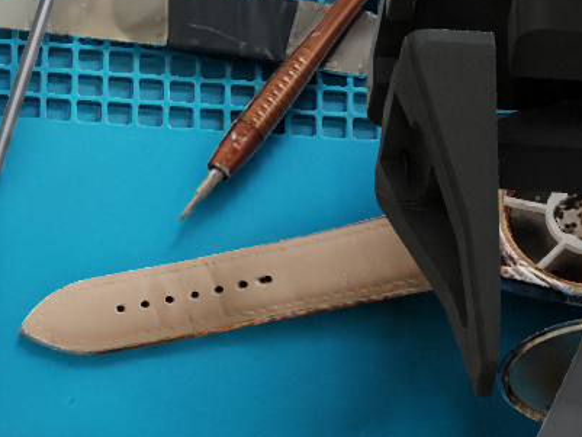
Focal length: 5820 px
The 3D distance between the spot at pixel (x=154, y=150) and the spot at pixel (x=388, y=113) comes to 16cm.
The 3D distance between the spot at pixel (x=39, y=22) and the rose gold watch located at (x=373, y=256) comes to 11cm.
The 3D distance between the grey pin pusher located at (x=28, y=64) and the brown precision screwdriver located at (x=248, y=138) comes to 6cm.
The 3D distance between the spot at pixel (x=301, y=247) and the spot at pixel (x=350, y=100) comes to 5cm.
